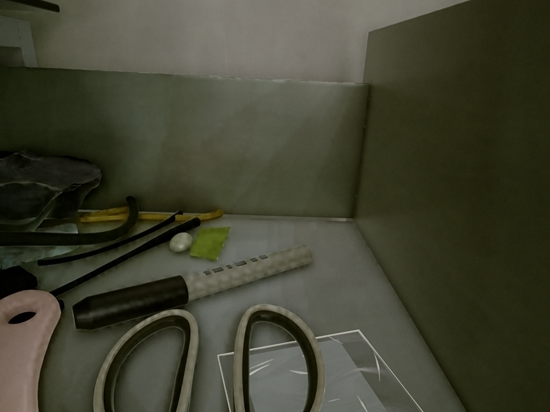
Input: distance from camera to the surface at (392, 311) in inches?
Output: 7.3 in or so.
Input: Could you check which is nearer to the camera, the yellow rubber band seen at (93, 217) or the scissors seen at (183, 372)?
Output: The scissors is in front.
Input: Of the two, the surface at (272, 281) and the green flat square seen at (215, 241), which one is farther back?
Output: the green flat square seen at (215, 241)
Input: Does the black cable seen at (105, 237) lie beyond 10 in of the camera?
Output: No
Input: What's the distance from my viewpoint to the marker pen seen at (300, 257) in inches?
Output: 8.5 in.
